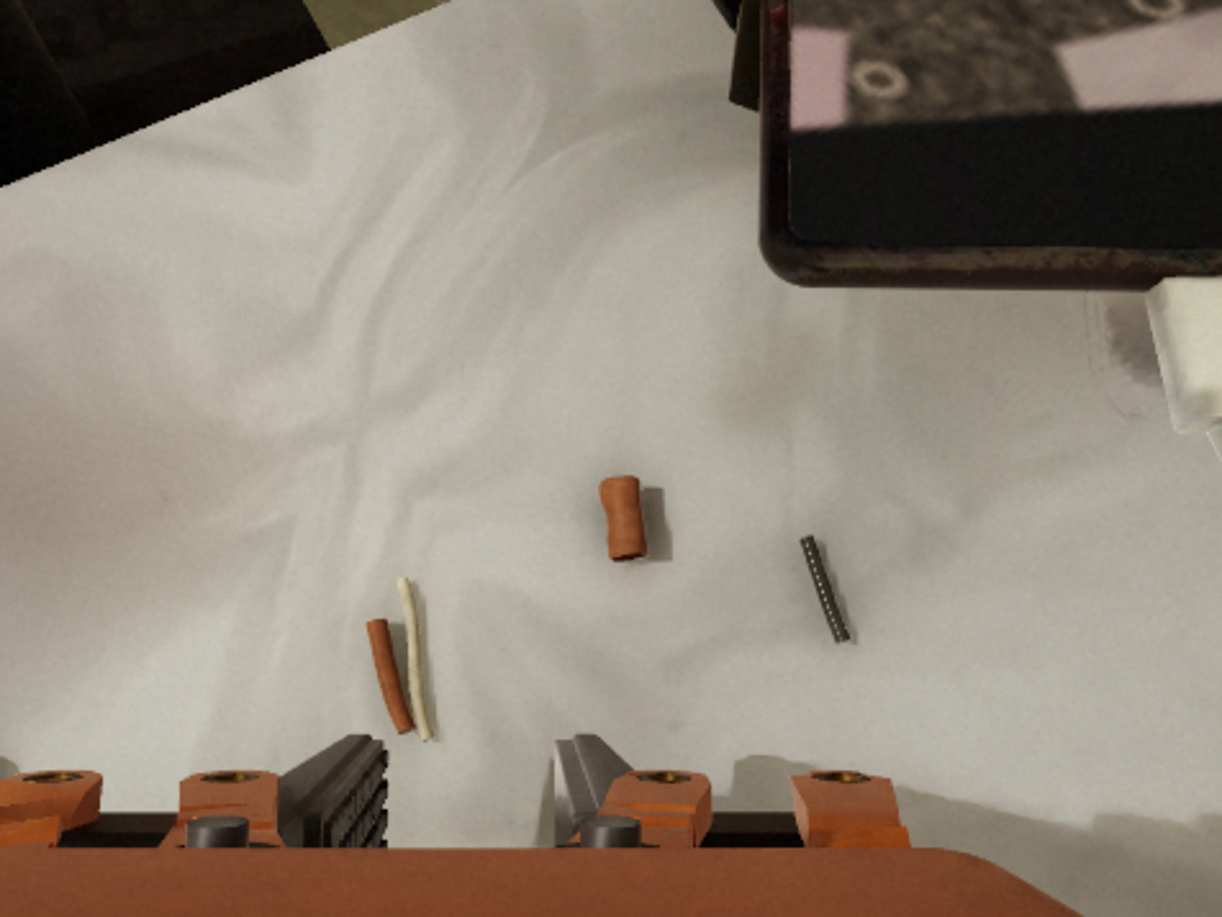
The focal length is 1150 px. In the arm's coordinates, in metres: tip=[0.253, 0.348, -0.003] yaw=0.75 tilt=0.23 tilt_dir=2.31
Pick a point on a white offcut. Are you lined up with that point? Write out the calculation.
White offcut: at (417, 646)
Spot straight below the gripper: (478, 812)
Gap right in the image ≈ -0.013 m
Gap up in the image ≈ 0.033 m
Image right, in the arm's axes = (cos(yaw), sin(yaw)) = (cos(0.75), sin(0.75)) = (0.732, 0.682)
Image up, in the arm's axes = (-sin(yaw), cos(yaw)) = (-0.682, 0.732)
Move = gap right × image right + gap up × image up = -0.013 × (0.732, 0.682) + 0.033 × (-0.682, 0.732) = (-0.032, 0.015) m
Target = tip + move = (0.253, 0.348) + (-0.032, 0.015) = (0.221, 0.363) m
Distance to move = √((-0.032)² + 0.015²) = 0.035 m
Lined up (within 0.02 m)? 0.035 ≥ 0.02, so no
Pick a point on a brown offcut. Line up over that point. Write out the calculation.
Brown offcut: at (381, 630)
Spot straight below the gripper: (478, 812)
Gap right in the image ≈ -0.021 m
Gap up in the image ≈ 0.036 m
Image right, in the arm's axes = (cos(yaw), sin(yaw)) = (cos(0.75), sin(0.75)) = (0.732, 0.682)
Image up, in the arm's axes = (-sin(yaw), cos(yaw)) = (-0.682, 0.732)
Move = gap right × image right + gap up × image up = -0.021 × (0.732, 0.682) + 0.036 × (-0.682, 0.732) = (-0.040, 0.012) m
Target = tip + move = (0.253, 0.348) + (-0.040, 0.012) = (0.213, 0.360) m
Distance to move = √((-0.040)² + 0.012²) = 0.042 m
Lined up before moving (within 0.02 m)? 0.042 ≥ 0.02, so no
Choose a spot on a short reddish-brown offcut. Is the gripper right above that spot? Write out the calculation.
Short reddish-brown offcut: at (625, 532)
Spot straight below the gripper: (478, 812)
Gap right in the image ≈ 0.030 m
Gap up in the image ≈ 0.056 m
Image right, in the arm's axes = (cos(yaw), sin(yaw)) = (cos(0.75), sin(0.75)) = (0.732, 0.682)
Image up, in the arm's axes = (-sin(yaw), cos(yaw)) = (-0.682, 0.732)
Move = gap right × image right + gap up × image up = 0.030 × (0.732, 0.682) + 0.056 × (-0.682, 0.732) = (-0.016, 0.061) m
Target = tip + move = (0.253, 0.348) + (-0.016, 0.061) = (0.237, 0.409) m
Distance to move = √((-0.016)² + 0.061²) = 0.063 m
Lined up (within 0.02 m)? 0.063 ≥ 0.02, so no
